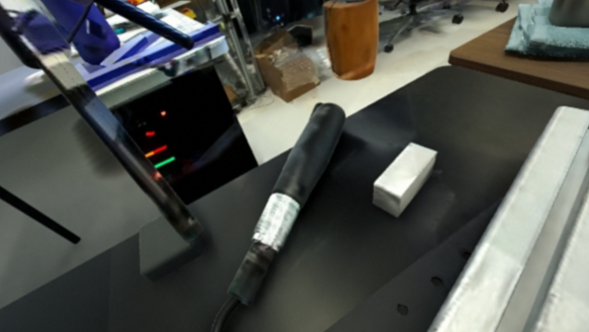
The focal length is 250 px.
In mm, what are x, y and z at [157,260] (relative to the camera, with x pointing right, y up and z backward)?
(-106, -72, -185)

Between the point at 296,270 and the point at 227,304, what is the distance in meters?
0.051

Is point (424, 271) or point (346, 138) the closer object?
point (424, 271)

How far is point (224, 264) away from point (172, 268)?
4.3cm

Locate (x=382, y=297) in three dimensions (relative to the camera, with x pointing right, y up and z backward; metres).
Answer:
(0.048, -0.074, -0.147)

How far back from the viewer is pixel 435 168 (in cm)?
21.8

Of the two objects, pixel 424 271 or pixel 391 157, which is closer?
pixel 424 271

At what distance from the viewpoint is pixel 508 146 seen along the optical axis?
0.219m

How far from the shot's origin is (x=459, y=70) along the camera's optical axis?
30.8 cm

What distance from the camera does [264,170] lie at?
0.838 feet

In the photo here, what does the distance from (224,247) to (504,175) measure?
0.733 ft

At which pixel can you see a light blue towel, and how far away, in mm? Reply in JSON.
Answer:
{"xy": [580, 41], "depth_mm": 315}

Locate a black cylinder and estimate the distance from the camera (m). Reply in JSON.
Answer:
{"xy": [323, 130], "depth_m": 0.227}

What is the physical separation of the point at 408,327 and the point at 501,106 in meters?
0.229

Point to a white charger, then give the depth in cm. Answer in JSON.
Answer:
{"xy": [411, 164], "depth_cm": 18.9}

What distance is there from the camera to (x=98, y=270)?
0.685 ft

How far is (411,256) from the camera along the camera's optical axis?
173 millimetres

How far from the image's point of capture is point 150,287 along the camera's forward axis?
0.189 m

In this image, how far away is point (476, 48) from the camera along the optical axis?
39.8 cm
